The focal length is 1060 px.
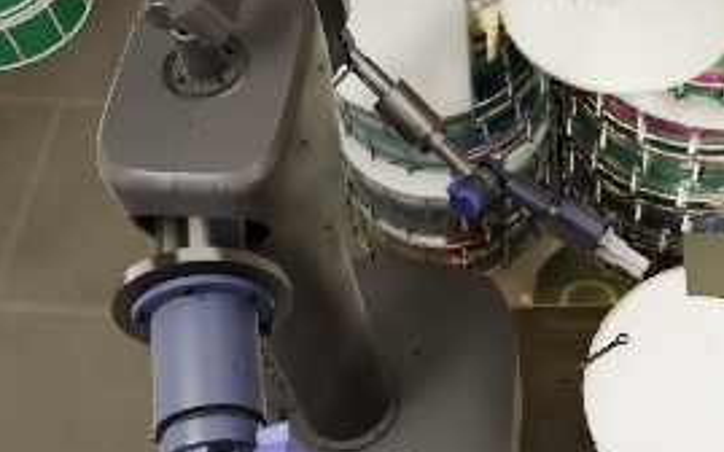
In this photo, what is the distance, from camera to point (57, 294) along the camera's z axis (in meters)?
2.580

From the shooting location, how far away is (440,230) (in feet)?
7.342

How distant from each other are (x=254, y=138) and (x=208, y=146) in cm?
4.5

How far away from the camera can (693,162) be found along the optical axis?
6.346 feet

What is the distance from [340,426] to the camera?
69.64 inches

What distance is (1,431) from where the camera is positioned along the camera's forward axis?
7.907 ft

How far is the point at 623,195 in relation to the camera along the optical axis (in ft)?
6.898

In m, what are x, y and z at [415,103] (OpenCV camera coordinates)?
(0.093, -0.204, 1.784)

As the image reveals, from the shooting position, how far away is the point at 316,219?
1.227 metres

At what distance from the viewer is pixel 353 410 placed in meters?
1.731

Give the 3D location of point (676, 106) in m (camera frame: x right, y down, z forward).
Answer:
(0.562, -0.216, 1.841)

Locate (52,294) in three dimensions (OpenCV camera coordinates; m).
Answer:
(-0.699, 0.161, 2.582)

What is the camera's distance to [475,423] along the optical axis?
5.953ft
